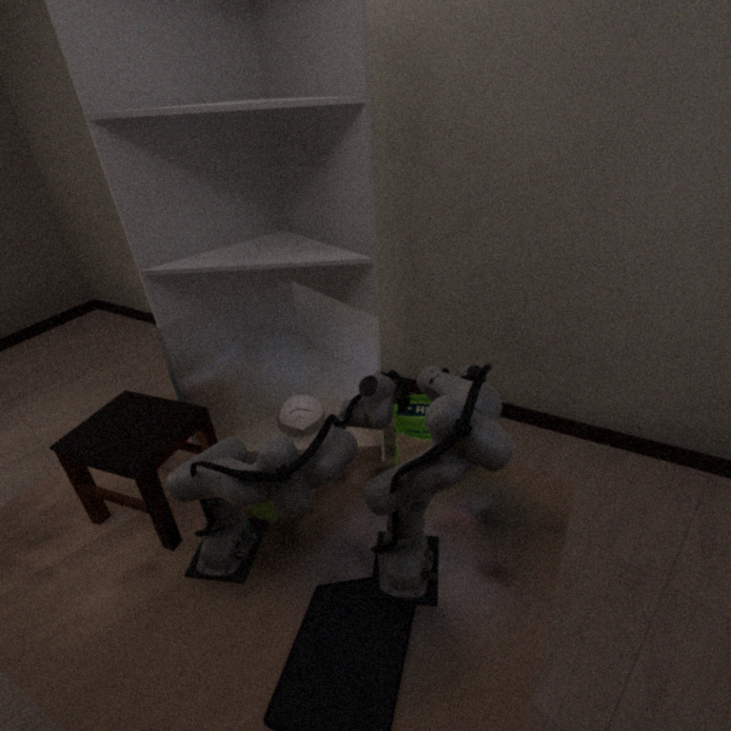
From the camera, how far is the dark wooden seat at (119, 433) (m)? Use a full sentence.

Measured from the camera, the dark wooden seat at (119, 433) is 1.6 m away.

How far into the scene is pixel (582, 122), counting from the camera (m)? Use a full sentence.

The range from the camera to pixel (582, 122) is 1.5 m.

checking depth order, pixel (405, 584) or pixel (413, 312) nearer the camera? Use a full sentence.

Of pixel (405, 584) and pixel (413, 312), the one in front from the camera's view is pixel (405, 584).

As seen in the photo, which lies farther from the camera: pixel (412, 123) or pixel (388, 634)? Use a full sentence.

Of pixel (412, 123) and pixel (388, 634), the camera is farther from pixel (412, 123).

